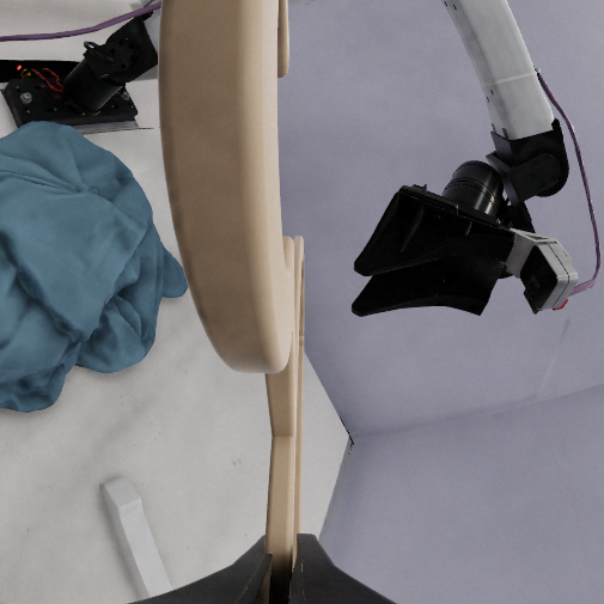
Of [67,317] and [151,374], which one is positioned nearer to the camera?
[67,317]

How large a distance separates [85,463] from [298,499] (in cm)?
22.2

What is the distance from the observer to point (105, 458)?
29.3cm

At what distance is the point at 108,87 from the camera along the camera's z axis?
336mm

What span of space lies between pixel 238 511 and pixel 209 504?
0.053m

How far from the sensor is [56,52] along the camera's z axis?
349 mm

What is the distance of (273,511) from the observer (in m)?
0.077

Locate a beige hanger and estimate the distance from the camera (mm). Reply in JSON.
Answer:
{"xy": [209, 8], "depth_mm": 18}

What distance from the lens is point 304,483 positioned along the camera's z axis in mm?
567

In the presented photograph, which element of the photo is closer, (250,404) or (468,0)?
(468,0)

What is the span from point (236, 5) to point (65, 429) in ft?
1.140

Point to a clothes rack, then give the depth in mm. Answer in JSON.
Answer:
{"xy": [132, 525], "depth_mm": 265}

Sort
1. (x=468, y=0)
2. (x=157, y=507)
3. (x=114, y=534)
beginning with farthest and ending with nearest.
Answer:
(x=157, y=507) > (x=114, y=534) > (x=468, y=0)

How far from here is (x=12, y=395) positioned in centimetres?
21.2

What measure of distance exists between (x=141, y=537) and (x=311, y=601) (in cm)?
32.2

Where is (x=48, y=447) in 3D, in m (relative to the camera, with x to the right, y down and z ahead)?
(-0.215, 0.119, 0.247)

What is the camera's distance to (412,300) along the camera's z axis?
29.7 centimetres

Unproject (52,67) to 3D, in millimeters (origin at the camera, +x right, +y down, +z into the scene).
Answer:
(-415, -404, 443)

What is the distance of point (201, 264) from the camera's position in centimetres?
2.7
